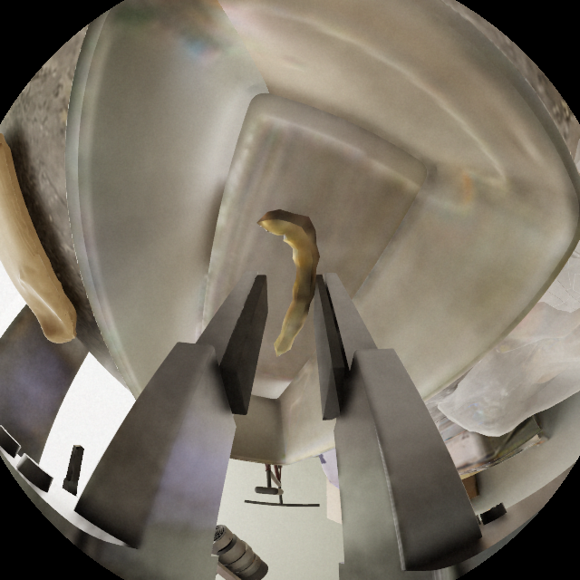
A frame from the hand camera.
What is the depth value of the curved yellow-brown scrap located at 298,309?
About 75 mm.
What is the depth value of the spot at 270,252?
About 122 mm.
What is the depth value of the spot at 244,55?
About 44 mm.
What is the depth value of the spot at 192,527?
About 16 mm.
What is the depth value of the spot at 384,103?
About 53 mm.
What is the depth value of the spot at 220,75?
About 50 mm.
